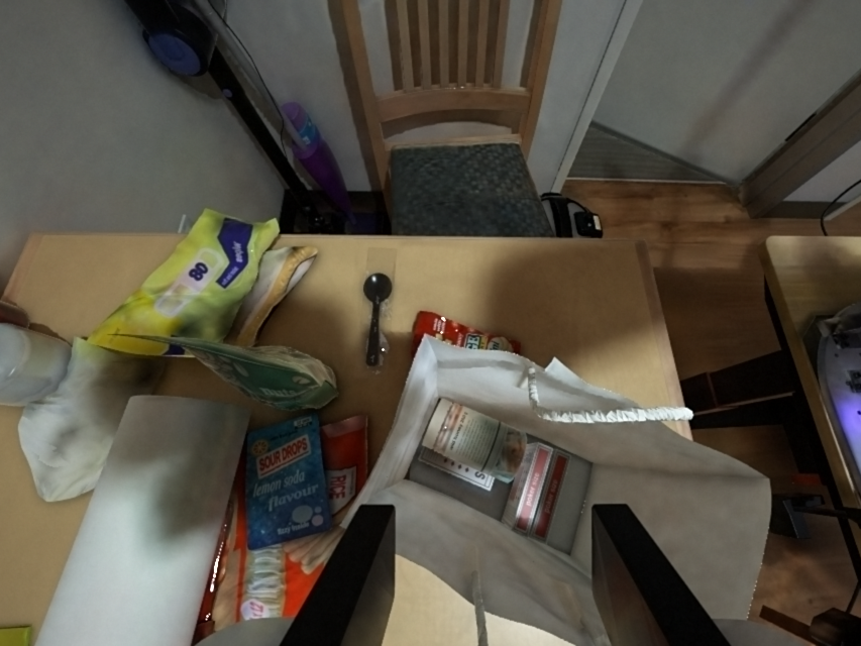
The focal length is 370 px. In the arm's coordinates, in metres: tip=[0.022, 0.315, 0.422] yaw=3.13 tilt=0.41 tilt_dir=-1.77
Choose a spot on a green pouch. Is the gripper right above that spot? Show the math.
Green pouch: at (284, 387)
Where the gripper would land: (452, 475)
Gap right in the picture ≈ -0.159 m
Gap up in the picture ≈ 0.079 m
Picture right, in the arm's axes = (cos(yaw), sin(yaw)) = (cos(3.13), sin(3.13)) = (-1.000, 0.012)
Picture up, in the arm's axes = (-sin(yaw), cos(yaw)) = (-0.012, -1.000)
Move = gap right · picture right + gap up · picture up = -0.159 · (-1.000, 0.012) + 0.079 · (-0.012, -1.000) = (0.158, -0.081) m
Target = tip + move = (0.022, 0.315) + (0.158, -0.081) = (0.180, 0.234) m
Length of the move = √(0.158² + (-0.081)²) = 0.178 m
Lined up (within 0.02 m)? 0.178 ≥ 0.02, so no
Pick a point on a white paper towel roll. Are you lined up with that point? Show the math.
White paper towel roll: at (128, 439)
Where the gripper would land: (452, 475)
Gap right in the picture ≈ -0.295 m
Gap up in the picture ≈ 0.034 m
Picture right, in the arm's axes = (cos(yaw), sin(yaw)) = (cos(3.13), sin(3.13)) = (-1.000, 0.012)
Picture up, in the arm's axes = (-sin(yaw), cos(yaw)) = (-0.012, -1.000)
Move = gap right · picture right + gap up · picture up = -0.295 · (-1.000, 0.012) + 0.034 · (-0.012, -1.000) = (0.295, -0.038) m
Target = tip + move = (0.022, 0.315) + (0.295, -0.038) = (0.317, 0.277) m
Length of the move = √(0.295² + (-0.038)²) = 0.297 m
Lined up (within 0.02 m)? 0.297 ≥ 0.02, so no
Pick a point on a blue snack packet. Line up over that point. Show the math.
Blue snack packet: at (284, 451)
Where the gripper would land: (452, 475)
Gap right in the picture ≈ -0.190 m
Gap up in the picture ≈ 0.025 m
Picture right, in the arm's axes = (cos(yaw), sin(yaw)) = (cos(3.13), sin(3.13)) = (-1.000, 0.012)
Picture up, in the arm's axes = (-sin(yaw), cos(yaw)) = (-0.012, -1.000)
Move = gap right · picture right + gap up · picture up = -0.190 · (-1.000, 0.012) + 0.025 · (-0.012, -1.000) = (0.190, -0.027) m
Target = tip + move = (0.022, 0.315) + (0.190, -0.027) = (0.212, 0.288) m
Length of the move = √(0.190² + (-0.027)²) = 0.192 m
Lined up before the move (within 0.02 m)? 0.192 ≥ 0.02, so no
